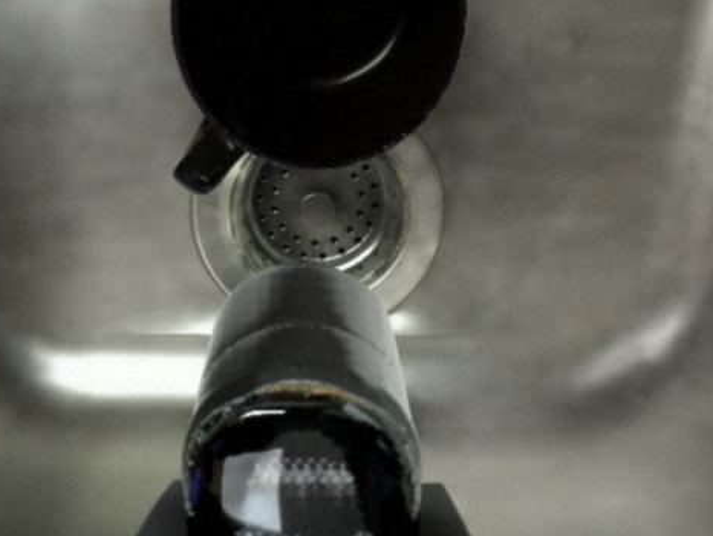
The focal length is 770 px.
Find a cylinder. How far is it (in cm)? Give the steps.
Position in the image: (257, 457)
Endpoints: (182, 479), (420, 479)
Span in the image = 420 - 182 = 238 px
True span: about 2.2 cm
Distance = focal length * true span / span in the image = 770 * 2.2 / 238 = 7.1 cm
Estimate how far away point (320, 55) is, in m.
0.325
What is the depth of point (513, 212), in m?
0.361
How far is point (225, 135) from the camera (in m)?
0.239
